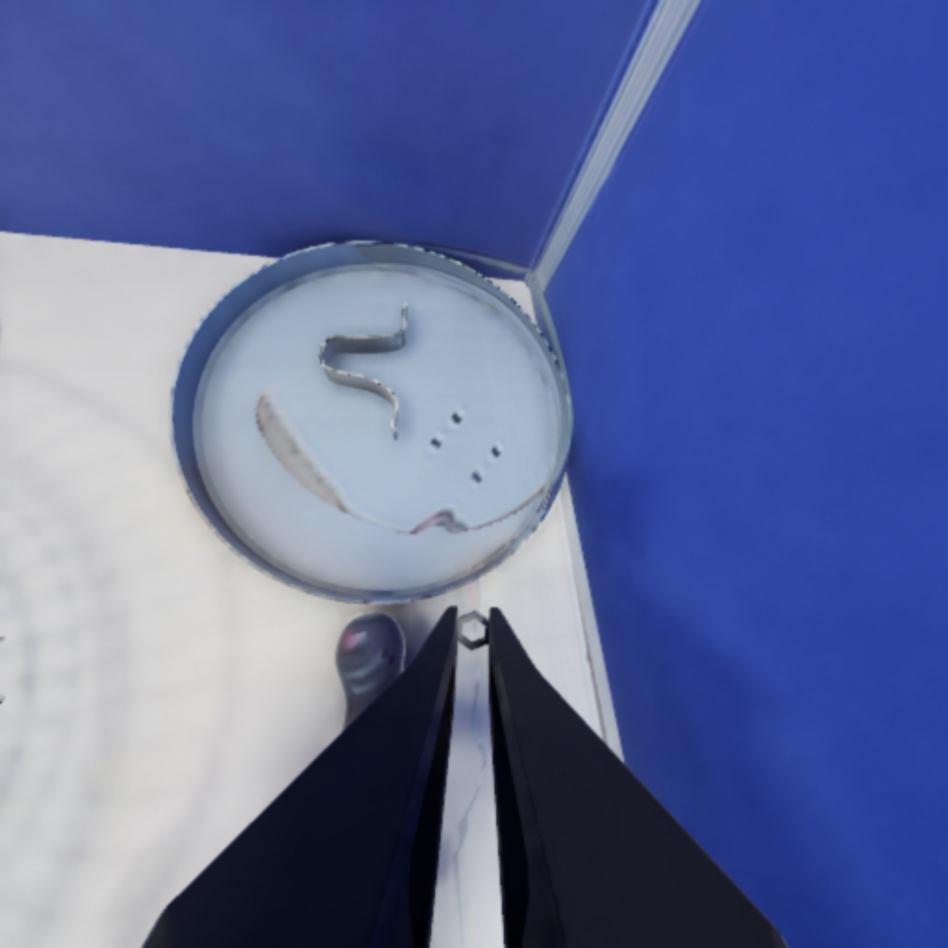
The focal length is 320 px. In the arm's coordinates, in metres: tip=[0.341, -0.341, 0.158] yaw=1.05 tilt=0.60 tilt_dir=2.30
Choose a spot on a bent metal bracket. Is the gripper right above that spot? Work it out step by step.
Bent metal bracket: pixel (326, 354)
Going straight down, the gripper lands at: (446, 591)
Offset right in the image ≈ -0.069 m
Offset up in the image ≈ 0.121 m
Image right, in the arm's axes = (cos(yaw), sin(yaw)) = (cos(1.05), sin(1.05)) = (0.498, 0.867)
Image up, in the arm's axes = (-sin(yaw), cos(yaw)) = (-0.867, 0.498)
Move = offset right · image right + offset up · image up = -0.069 · (0.498, 0.867) + 0.121 · (-0.867, 0.498) = (-0.139, 0.000) m
Goal = tip + move = (0.341, -0.341) + (-0.139, 0.000) = (0.202, -0.341) m
Distance to move = √((-0.139)² + 0.000²) = 0.139 m
Lined up (within 0.02 m)? 0.139 ≥ 0.02, so no
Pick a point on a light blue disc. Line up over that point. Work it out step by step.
Light blue disc: pixel (260, 474)
Going straight down, the gripper lands at: (446, 591)
Offset right in the image ≈ -0.095 m
Offset up in the image ≈ 0.056 m
Image right, in the arm's axes = (cos(yaw), sin(yaw)) = (cos(1.05), sin(1.05)) = (0.498, 0.867)
Image up, in the arm's axes = (-sin(yaw), cos(yaw)) = (-0.867, 0.498)
Move = offset right · image right + offset up · image up = -0.095 · (0.498, 0.867) + 0.056 · (-0.867, 0.498) = (-0.096, -0.054) m
Goal = tip + move = (0.341, -0.341) + (-0.096, -0.054) = (0.245, -0.395) m
Distance to move = √((-0.096)² + (-0.054)²) = 0.110 m
Lined up before moving (within 0.02 m)? 0.110 ≥ 0.02, so no
